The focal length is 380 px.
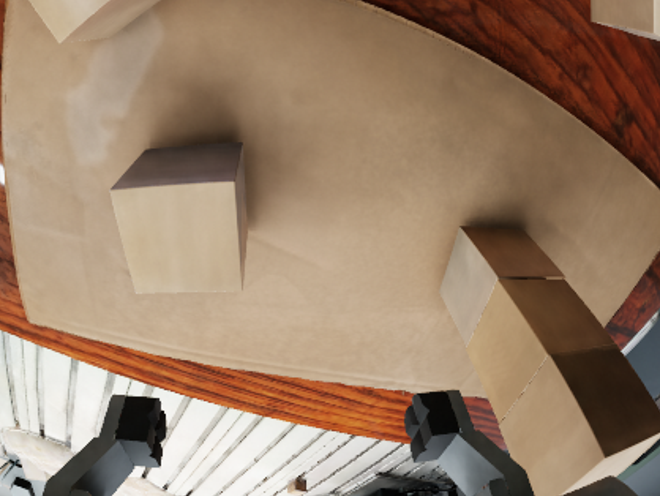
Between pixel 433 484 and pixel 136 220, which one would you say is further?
pixel 433 484

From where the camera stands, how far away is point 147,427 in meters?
0.086

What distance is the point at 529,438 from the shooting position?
161 mm

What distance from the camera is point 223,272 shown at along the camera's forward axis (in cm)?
18.1

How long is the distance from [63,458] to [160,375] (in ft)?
0.902

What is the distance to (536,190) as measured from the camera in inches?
9.93

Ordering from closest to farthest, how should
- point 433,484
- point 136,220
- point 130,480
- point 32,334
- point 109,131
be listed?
point 136,220 → point 109,131 → point 32,334 → point 130,480 → point 433,484

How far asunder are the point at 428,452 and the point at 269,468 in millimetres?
421

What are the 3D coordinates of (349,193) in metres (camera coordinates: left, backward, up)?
(-0.013, -0.235, 0.034)

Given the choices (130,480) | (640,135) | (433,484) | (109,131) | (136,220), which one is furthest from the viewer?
(433,484)

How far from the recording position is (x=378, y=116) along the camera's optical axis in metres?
0.212

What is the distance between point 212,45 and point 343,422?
376 mm

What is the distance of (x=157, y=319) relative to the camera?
0.877 feet

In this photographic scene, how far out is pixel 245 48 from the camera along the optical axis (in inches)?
7.07

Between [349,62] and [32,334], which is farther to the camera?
[32,334]

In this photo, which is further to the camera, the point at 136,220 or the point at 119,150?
the point at 119,150

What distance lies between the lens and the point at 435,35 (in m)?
0.189

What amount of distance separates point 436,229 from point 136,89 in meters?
0.210

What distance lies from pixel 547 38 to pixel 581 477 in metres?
0.248

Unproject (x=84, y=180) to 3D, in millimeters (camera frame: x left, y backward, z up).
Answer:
(151, -199, 45)

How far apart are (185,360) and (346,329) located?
0.473ft

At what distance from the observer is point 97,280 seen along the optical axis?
240 millimetres

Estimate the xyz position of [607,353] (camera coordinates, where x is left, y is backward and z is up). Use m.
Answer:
(-0.151, -0.162, -0.051)
